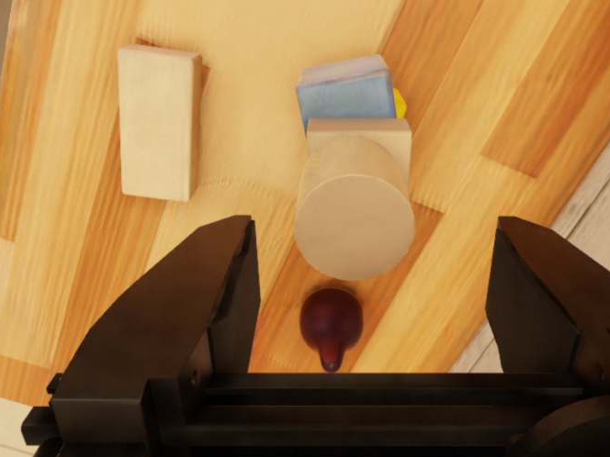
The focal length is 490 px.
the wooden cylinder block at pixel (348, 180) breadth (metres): 0.027
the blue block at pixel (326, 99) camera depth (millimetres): 149
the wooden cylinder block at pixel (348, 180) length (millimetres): 39
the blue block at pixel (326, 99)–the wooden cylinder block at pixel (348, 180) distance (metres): 0.045
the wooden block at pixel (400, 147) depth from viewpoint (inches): 5.5
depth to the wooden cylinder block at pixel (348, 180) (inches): 4.4
